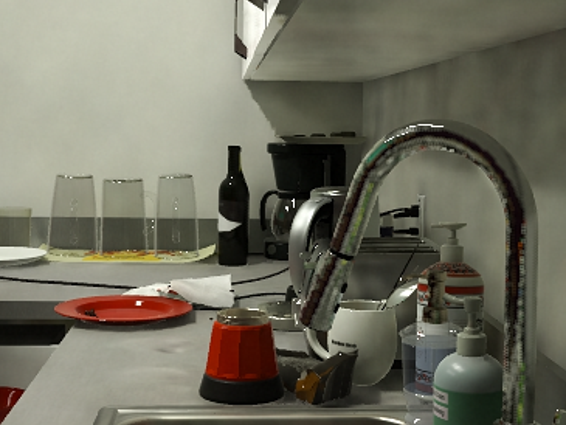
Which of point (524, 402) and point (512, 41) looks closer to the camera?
point (524, 402)

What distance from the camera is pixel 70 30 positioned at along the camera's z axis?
2751 millimetres

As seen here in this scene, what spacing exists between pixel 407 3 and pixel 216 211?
1.909 metres

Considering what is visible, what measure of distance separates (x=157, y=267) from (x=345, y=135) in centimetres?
61.4

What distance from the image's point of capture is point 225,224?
8.353ft

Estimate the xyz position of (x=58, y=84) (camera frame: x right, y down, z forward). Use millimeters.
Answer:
(-620, -353, 2763)

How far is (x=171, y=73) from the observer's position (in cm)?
277.8

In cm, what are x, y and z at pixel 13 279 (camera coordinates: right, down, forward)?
(-61.2, 15.3, 226.8)

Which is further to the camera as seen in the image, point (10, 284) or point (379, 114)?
point (379, 114)

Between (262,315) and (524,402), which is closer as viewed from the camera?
(524,402)

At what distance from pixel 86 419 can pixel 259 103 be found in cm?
167.0

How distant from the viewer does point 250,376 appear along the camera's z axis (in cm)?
131.4

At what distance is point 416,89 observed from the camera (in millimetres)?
2037

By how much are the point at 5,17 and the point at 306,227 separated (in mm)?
1398

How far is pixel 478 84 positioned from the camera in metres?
1.540

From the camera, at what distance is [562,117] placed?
3.794ft

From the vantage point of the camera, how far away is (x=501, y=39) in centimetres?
132.2
